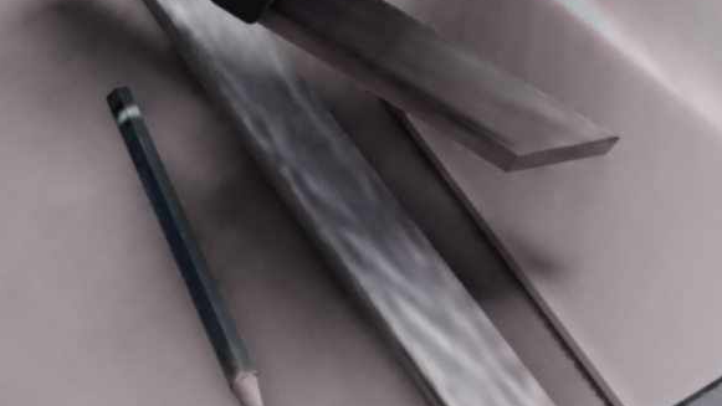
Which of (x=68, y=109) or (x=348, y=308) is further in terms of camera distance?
(x=68, y=109)

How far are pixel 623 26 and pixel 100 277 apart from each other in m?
0.205

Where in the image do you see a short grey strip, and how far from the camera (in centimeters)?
[496,384], 25.2 centimeters

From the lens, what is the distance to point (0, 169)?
0.908ft

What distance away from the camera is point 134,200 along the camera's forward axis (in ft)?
0.912

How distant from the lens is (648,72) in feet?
1.103

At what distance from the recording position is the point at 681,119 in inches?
12.84

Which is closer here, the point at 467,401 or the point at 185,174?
the point at 467,401

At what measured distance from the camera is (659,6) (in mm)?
357

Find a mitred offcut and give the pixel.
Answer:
(361,46)

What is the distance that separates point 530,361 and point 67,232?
136mm

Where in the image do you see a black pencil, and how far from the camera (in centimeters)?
(211, 306), 25.5 centimeters

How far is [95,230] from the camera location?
27.0cm

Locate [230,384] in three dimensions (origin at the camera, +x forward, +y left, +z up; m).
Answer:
(0.247, 0.034, -0.047)

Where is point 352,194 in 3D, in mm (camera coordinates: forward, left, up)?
(279, 3, 2)

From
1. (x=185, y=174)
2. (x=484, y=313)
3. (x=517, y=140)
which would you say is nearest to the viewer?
(x=517, y=140)

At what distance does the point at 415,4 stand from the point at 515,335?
0.128 metres

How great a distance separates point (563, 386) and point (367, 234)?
0.070 meters

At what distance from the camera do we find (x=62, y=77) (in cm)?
29.9

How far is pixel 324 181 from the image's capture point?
280mm
